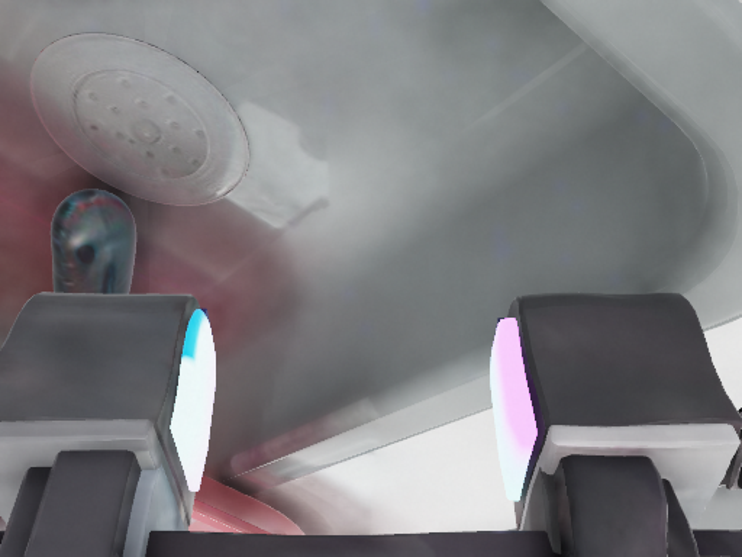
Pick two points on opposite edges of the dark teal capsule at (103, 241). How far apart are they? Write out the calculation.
Real span: about 2.4 cm
Edges: (51, 241), (135, 241)
Span in the image = 135 - 51 = 84 px
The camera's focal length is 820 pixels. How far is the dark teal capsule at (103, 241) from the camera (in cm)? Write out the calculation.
Distance = focal length * real span / span in the image = 820 * 2.4 / 84 = 23.4 cm
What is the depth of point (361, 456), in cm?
23.1
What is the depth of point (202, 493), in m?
0.250
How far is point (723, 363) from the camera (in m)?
0.159
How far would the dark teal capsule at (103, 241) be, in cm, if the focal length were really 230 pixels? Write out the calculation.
Distance = focal length * real span / span in the image = 230 * 2.4 / 84 = 6.6 cm
